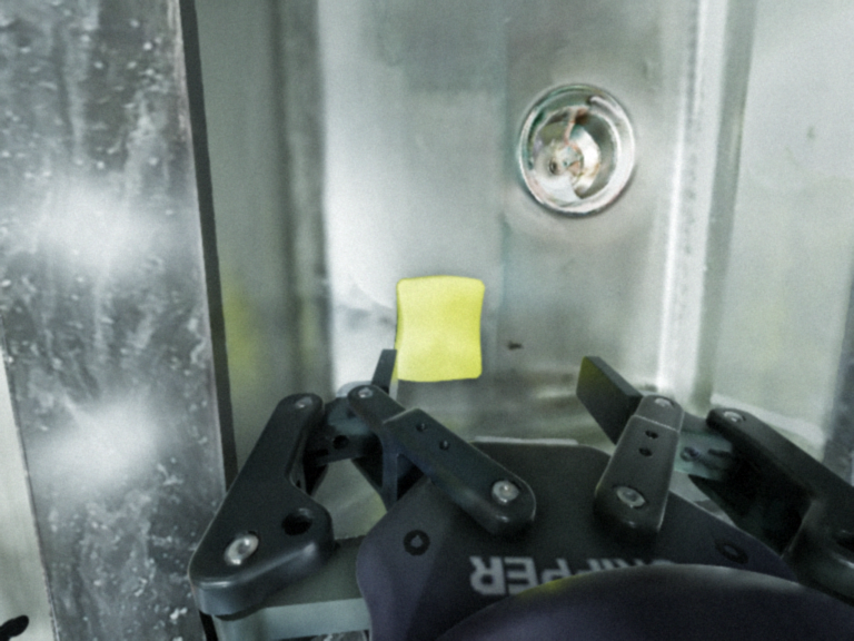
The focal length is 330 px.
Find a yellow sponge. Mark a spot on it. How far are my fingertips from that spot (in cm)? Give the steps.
Where the fingertips would meet: at (483, 358), depth: about 16.8 cm
Yellow sponge: at (442, 354), depth: about 28.7 cm
Ahead = object depth - fingertip depth = 28.7 - 16.8 = 11.9 cm
Right of the fingertips: about -1.6 cm
Down from the fingertips: about 1.0 cm
Total distance = sqrt(ahead^2 + right^2 + down^2) = sqrt(11.9^2 + (-1.6)^2 + 1.0^2) = 12.0 cm
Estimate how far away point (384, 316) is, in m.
0.302
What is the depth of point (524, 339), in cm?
32.3
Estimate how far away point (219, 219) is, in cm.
16.5
